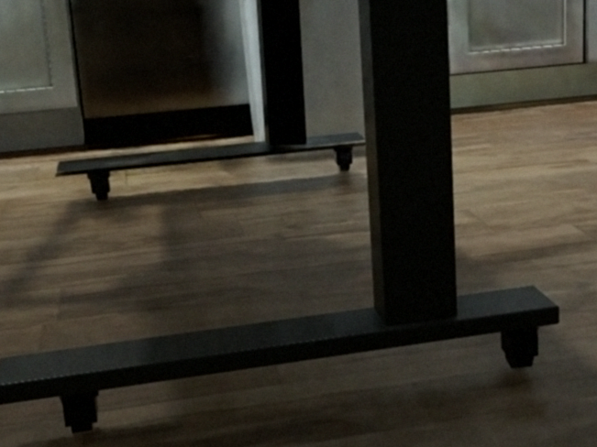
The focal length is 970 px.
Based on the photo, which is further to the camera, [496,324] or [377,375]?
[377,375]

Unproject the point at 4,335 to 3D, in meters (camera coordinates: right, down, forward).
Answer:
(-0.433, 0.164, 1.469)

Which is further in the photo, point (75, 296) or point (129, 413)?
point (75, 296)

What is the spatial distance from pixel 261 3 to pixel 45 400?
1.06 meters

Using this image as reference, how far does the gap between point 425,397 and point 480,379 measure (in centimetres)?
8.4

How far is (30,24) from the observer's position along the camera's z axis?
2.50 meters

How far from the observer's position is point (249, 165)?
2359 mm

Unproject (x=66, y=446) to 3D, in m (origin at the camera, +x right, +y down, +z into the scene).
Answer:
(-0.265, 0.254, 1.152)

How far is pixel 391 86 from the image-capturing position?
1.09 meters

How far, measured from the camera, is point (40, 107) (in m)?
2.55

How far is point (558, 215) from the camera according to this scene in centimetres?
184.2

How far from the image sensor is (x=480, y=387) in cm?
121.8

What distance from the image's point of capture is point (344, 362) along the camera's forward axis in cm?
131.0

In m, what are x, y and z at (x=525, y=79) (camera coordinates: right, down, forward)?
(0.688, -0.435, 2.897)

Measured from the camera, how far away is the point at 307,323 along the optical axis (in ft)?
3.93

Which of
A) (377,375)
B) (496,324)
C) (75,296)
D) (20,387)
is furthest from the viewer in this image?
(75,296)

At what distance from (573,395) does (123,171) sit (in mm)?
1448

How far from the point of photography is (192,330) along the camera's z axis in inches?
56.81

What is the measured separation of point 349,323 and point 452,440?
0.18m

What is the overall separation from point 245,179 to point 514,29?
3.329 feet

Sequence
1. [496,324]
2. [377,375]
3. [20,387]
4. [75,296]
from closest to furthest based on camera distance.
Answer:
[20,387], [496,324], [377,375], [75,296]

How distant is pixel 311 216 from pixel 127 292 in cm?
46.5
